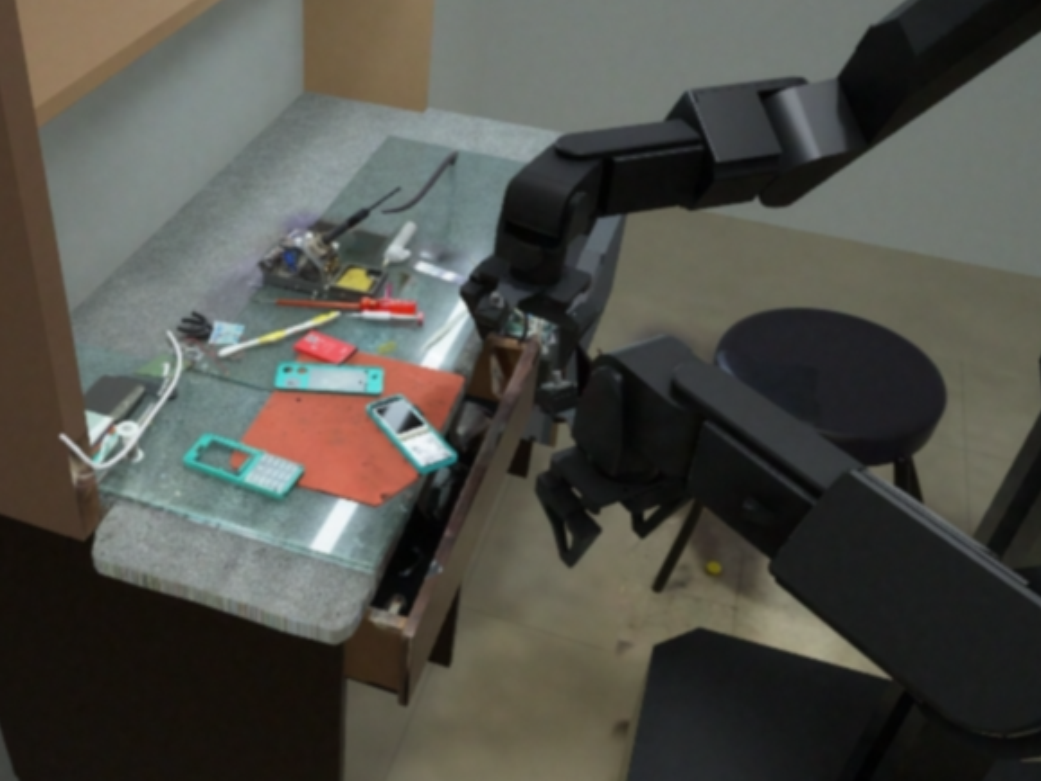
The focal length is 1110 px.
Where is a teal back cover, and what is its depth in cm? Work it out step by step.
Pixel: (320, 375)
Opposite edges: (275, 376), (382, 382)
Size in pixels = sqrt((382 - 275)**2 + (382 - 376)**2) = 107 px
Physical size ~ 12.8 cm
Distance from the camera = focal length * physical size / size in pixels = 1110 * 12.8 / 107 = 132.8 cm
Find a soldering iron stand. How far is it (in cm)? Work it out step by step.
Pixel: (302, 247)
Opposite edges: (266, 253), (388, 277)
Size in pixels = sqrt((388 - 266)**2 + (277 - 253)**2) = 124 px
Physical size ~ 17.2 cm
Distance from the camera = focal length * physical size / size in pixels = 1110 * 17.2 / 124 = 154.0 cm
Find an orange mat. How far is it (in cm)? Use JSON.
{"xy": [317, 425], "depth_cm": 125.4}
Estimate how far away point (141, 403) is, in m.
1.278
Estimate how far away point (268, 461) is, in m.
1.193
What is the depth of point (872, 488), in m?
0.649
